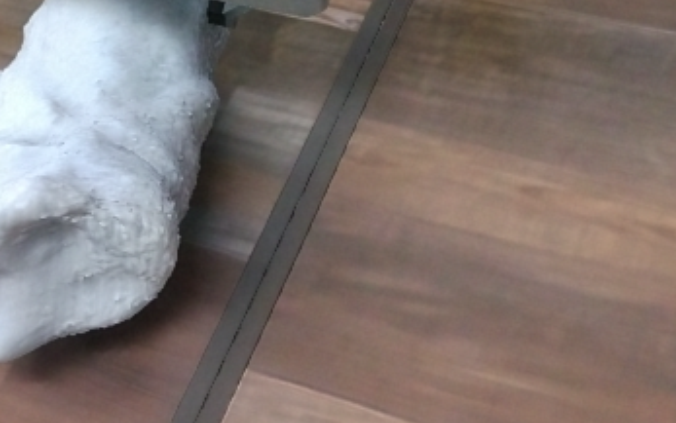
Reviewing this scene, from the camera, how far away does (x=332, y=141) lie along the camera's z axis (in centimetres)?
70.7

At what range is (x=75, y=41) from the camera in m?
0.63

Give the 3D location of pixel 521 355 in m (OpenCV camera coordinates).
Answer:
(0.084, 0.066, 0.625)

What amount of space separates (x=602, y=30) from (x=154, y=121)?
264mm

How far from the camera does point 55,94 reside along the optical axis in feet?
2.02

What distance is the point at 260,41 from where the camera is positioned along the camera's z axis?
755 mm

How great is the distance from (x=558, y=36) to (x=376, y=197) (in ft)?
0.47

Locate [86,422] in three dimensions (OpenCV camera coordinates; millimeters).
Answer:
(-118, 98, 628)

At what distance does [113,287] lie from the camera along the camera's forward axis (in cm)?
60.5

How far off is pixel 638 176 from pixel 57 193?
29.3cm

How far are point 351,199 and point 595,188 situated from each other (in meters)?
0.12

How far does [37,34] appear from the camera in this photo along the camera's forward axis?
2.118 ft

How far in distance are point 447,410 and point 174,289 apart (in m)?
0.15

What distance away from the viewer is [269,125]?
2.359ft

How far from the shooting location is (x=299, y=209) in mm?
684

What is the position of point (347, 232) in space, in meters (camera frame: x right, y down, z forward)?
(0.005, 0.011, 0.674)

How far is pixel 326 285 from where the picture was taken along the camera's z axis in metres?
0.66
